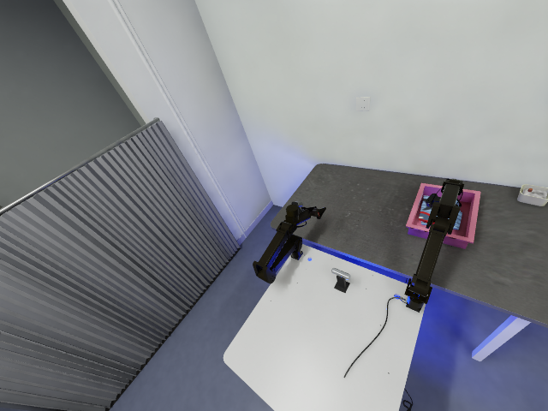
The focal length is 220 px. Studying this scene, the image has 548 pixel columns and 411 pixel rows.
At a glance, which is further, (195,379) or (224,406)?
(195,379)

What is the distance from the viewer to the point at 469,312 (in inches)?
59.68

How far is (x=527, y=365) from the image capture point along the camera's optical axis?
1269 millimetres

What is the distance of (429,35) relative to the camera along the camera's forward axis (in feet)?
3.412

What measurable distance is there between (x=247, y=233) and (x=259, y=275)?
149.5 centimetres

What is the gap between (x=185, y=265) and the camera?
1944 millimetres

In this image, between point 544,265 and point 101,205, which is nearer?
point 544,265

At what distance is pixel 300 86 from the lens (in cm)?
156.3

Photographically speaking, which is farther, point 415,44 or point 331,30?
point 331,30

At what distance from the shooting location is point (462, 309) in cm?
153.6

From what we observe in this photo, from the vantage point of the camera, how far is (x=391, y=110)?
4.421 feet

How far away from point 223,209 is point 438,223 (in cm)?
176.3

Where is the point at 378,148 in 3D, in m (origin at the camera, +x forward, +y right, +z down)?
(1.560, 0.725, -0.397)

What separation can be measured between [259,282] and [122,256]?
1144mm

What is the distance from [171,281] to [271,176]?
1.402 metres

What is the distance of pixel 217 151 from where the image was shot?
2010 mm

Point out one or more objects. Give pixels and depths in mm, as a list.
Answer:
- white tub (527,199): 1154 mm

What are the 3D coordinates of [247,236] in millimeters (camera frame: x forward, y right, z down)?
(2585, -302, 361)
